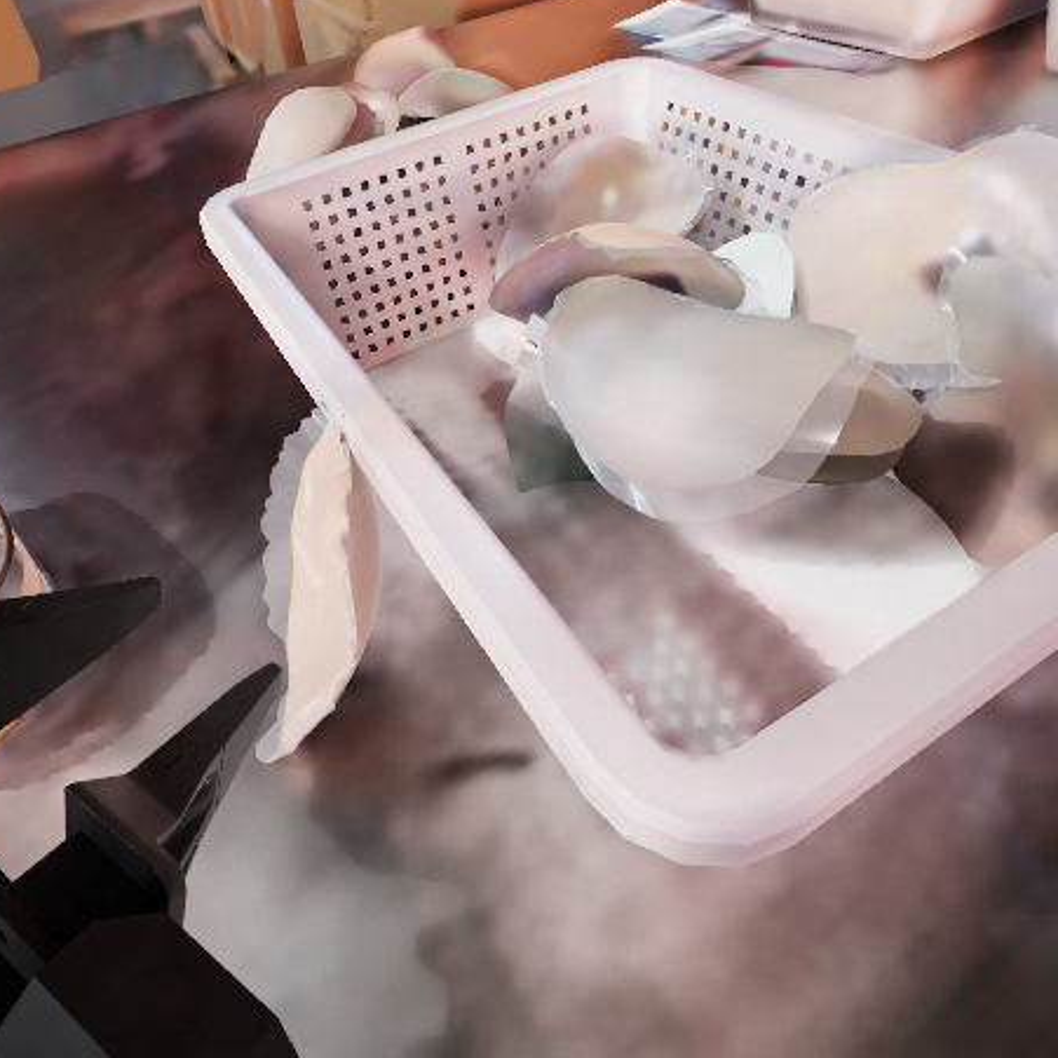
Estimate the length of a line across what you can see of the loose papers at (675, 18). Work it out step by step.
Real size ≈ 14.8 cm
Edges: (615, 28), (730, 9)
Size in the image = √((730 − 615)² + (28 − 9)²) = 117 px
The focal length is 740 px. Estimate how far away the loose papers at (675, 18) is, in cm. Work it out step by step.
Distance = focal length × real size ÷ size in the image = 740 × 14.8 ÷ 117 = 93.6 cm
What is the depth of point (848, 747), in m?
0.160
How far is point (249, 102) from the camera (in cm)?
90.6
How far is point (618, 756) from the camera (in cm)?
16.4
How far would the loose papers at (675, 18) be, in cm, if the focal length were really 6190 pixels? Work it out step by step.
Distance = focal length × real size ÷ size in the image = 6190 × 14.8 ÷ 117 = 783.0 cm
